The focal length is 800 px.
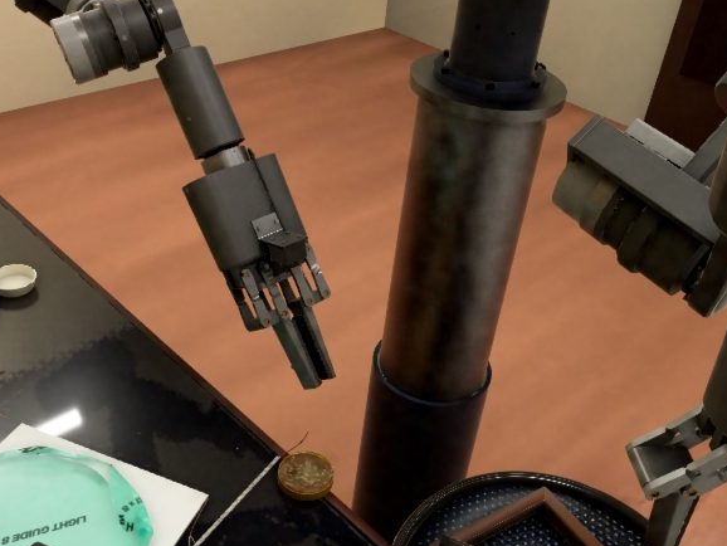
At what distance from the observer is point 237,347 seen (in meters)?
2.38

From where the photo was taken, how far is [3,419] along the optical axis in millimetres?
787

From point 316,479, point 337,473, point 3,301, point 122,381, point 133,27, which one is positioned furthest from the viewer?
point 337,473

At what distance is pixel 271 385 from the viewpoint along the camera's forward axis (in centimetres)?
226.4

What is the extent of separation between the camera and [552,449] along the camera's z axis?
2171 mm

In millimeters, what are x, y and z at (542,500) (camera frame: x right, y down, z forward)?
(212, 269, 958)

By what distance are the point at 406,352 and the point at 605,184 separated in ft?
1.87

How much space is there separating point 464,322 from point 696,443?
2.076ft

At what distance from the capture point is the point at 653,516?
0.46m

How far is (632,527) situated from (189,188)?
0.68 metres

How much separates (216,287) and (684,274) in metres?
2.16

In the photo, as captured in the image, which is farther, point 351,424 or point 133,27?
point 351,424

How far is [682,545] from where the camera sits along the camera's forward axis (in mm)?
1955

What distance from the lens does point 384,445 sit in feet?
3.96

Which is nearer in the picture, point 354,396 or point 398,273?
point 398,273

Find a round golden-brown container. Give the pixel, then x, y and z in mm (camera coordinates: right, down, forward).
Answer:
(302, 467), at (-58, 184, 766)

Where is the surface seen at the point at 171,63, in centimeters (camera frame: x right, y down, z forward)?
(-16.3, -17.8, 68.1)

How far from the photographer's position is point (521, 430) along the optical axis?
2.22m
